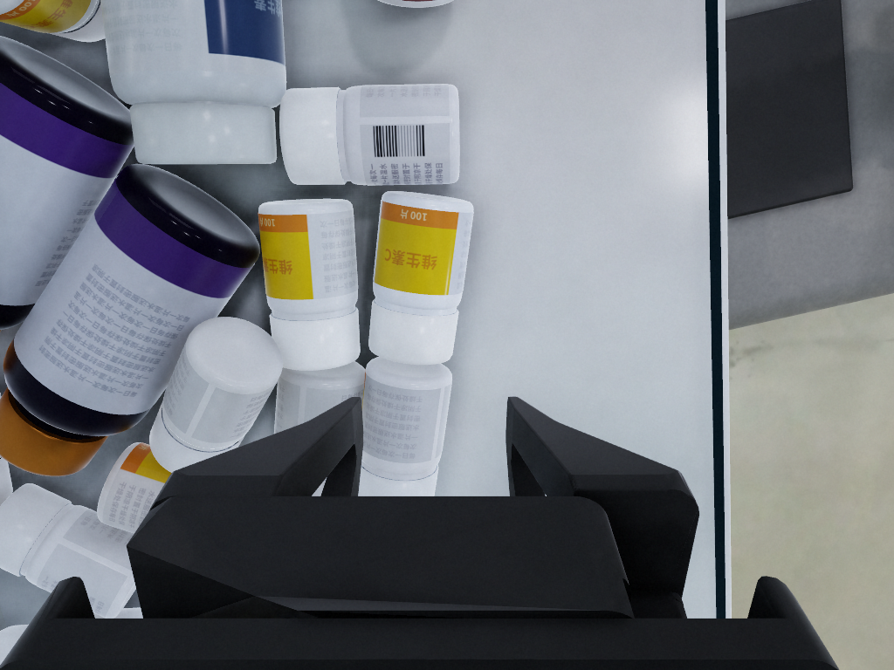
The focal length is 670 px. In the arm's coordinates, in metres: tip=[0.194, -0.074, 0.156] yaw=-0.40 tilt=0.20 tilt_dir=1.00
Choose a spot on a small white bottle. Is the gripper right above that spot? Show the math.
Small white bottle: at (230, 402)
Going straight down, the gripper lands at: (431, 352)
Error right in the image ≈ -0.061 m
Error up in the image ≈ -0.002 m
Image right, in the arm's axes = (cos(yaw), sin(yaw)) = (cos(-0.40), sin(-0.40)) = (0.921, -0.389)
Image up, in the arm's axes = (-sin(yaw), cos(yaw)) = (0.389, 0.921)
Move = error right × image right + error up × image up = -0.061 × (0.921, -0.389) + (-0.002) × (0.389, 0.921) = (-0.057, 0.022) m
New position = tip + move = (0.194, -0.074) + (-0.057, 0.022) = (0.137, -0.052) m
Distance to move = √((-0.057)² + 0.022²) = 0.061 m
Lined up (within 0.02 m)? 0.061 ≥ 0.02, so no
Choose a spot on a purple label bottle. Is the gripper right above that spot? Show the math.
Purple label bottle: at (102, 306)
Going straight down, the gripper lands at: (431, 352)
Error right in the image ≈ -0.095 m
Error up in the image ≈ 0.028 m
Image right, in the arm's axes = (cos(yaw), sin(yaw)) = (cos(-0.40), sin(-0.40)) = (0.921, -0.389)
Image up, in the arm's axes = (-sin(yaw), cos(yaw)) = (0.389, 0.921)
Move = error right × image right + error up × image up = -0.095 × (0.921, -0.389) + 0.028 × (0.389, 0.921) = (-0.077, 0.063) m
New position = tip + move = (0.194, -0.074) + (-0.077, 0.063) = (0.117, -0.011) m
Distance to move = √((-0.077)² + 0.063²) = 0.099 m
Lined up (within 0.02 m)? 0.099 ≥ 0.02, so no
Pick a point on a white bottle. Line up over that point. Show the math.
White bottle: at (442, 235)
Going straight down, the gripper lands at: (431, 352)
Error right in the image ≈ 0.003 m
Error up in the image ≈ 0.046 m
Image right, in the arm's axes = (cos(yaw), sin(yaw)) = (cos(-0.40), sin(-0.40)) = (0.921, -0.389)
Image up, in the arm's axes = (-sin(yaw), cos(yaw)) = (0.389, 0.921)
Move = error right × image right + error up × image up = 0.003 × (0.921, -0.389) + 0.046 × (0.389, 0.921) = (0.021, 0.041) m
New position = tip + move = (0.194, -0.074) + (0.021, 0.041) = (0.215, -0.033) m
Distance to move = √(0.021² + 0.041²) = 0.046 m
Lined up before moving (within 0.02 m)? 0.046 ≥ 0.02, so no
